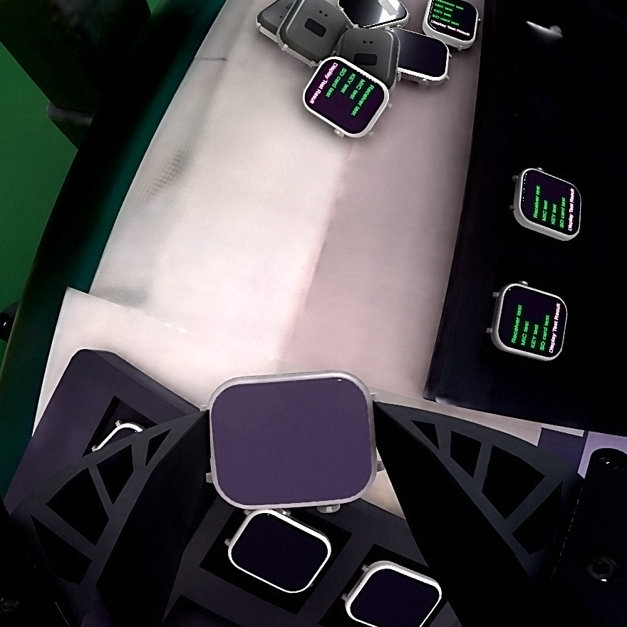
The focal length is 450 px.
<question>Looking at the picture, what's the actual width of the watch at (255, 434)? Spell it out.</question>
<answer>Forty-three millimetres</answer>
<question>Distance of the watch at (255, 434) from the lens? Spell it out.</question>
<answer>One hundred twelve millimetres</answer>
